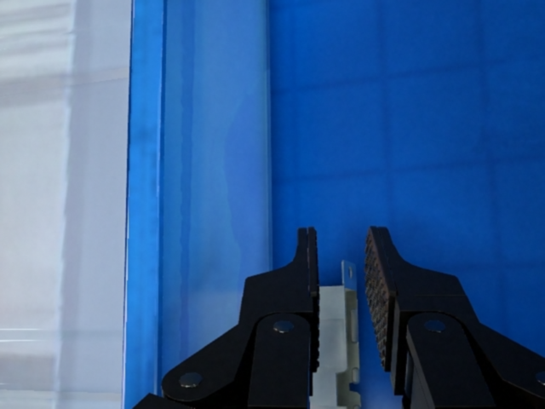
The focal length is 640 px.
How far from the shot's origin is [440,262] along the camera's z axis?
7.83 inches

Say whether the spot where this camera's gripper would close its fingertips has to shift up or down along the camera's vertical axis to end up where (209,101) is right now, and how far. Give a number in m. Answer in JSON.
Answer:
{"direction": "up", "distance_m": 0.042}

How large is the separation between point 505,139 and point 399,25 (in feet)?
0.174

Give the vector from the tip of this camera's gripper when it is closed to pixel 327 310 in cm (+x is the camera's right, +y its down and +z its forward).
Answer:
(-0.2, 1.9, 1.8)

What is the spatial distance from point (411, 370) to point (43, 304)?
17.7cm

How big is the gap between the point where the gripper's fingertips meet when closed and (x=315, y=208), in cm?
4.4

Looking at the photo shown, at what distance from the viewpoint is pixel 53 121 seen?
0.890 feet

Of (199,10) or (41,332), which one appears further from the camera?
(41,332)

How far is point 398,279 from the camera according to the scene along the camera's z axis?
0.453ft

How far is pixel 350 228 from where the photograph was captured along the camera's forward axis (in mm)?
210

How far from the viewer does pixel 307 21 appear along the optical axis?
0.230 m

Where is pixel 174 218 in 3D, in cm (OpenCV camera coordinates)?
(-2.4, 0.3, 15.8)

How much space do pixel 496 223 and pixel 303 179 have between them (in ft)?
0.208

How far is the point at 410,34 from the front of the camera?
216 millimetres

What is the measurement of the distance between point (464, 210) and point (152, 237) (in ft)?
0.328

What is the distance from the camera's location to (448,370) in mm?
110

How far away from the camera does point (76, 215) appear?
25.9cm

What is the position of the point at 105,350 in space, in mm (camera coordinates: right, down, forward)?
(-62, 54, 238)

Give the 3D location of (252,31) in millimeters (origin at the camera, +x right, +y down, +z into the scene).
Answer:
(-7, -59, 222)

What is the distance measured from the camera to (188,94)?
0.171m

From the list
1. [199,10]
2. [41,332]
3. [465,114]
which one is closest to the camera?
[199,10]

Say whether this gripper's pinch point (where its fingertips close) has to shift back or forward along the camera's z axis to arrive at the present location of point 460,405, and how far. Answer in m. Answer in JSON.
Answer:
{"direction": "back", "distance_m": 0.071}

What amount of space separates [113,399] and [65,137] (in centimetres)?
10.8

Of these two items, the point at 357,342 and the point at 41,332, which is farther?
the point at 41,332

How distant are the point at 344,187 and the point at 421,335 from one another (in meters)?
0.099

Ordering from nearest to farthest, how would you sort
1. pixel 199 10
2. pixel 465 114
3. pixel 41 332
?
pixel 199 10 → pixel 465 114 → pixel 41 332

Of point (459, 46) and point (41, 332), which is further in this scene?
point (41, 332)
